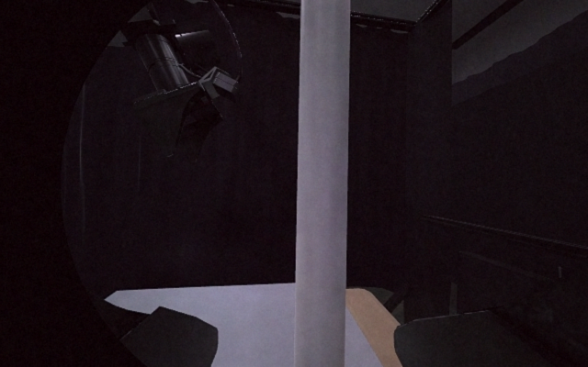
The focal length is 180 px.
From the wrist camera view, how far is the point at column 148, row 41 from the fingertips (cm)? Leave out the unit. 44.6
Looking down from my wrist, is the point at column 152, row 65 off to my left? yes
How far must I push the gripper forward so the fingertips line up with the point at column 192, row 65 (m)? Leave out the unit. 0.248
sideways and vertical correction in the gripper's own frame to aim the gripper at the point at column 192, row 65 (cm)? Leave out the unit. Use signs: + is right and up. (-19.5, 29.1)
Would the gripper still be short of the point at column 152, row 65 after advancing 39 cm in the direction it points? no
